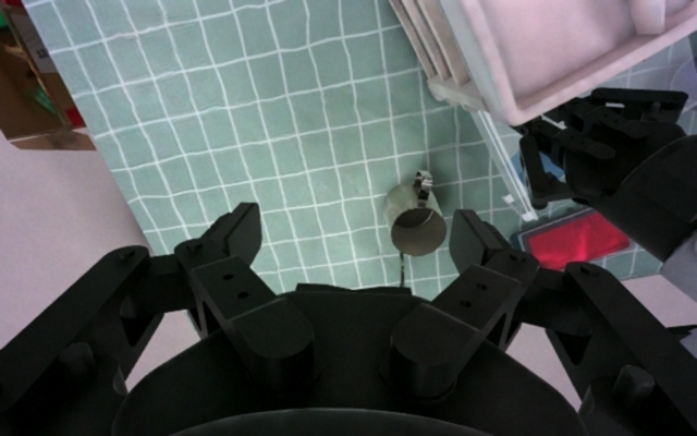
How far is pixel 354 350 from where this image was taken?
7.0 centimetres

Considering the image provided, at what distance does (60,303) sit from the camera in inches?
3.14

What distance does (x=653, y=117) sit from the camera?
0.25 m

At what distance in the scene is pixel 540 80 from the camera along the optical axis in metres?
0.21

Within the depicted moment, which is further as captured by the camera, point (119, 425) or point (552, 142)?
point (552, 142)

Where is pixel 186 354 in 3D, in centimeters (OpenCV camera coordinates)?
(-3.3, 2.8, 6.8)

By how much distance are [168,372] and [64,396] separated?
22mm

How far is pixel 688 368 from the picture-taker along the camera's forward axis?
0.07 metres

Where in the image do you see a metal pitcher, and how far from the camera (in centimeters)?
[417,203], 37.8 centimeters

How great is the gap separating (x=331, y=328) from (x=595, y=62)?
230 mm

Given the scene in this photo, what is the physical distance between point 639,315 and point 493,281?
0.114 ft

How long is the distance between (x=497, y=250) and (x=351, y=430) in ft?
0.32

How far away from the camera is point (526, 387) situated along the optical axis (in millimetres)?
63

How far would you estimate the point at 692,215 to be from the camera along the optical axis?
16.5cm

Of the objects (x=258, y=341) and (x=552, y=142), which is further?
(x=552, y=142)

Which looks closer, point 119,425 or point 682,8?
point 119,425

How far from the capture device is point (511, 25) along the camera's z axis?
0.656 feet

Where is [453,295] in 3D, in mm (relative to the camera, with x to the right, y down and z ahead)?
(24, 18, 78)
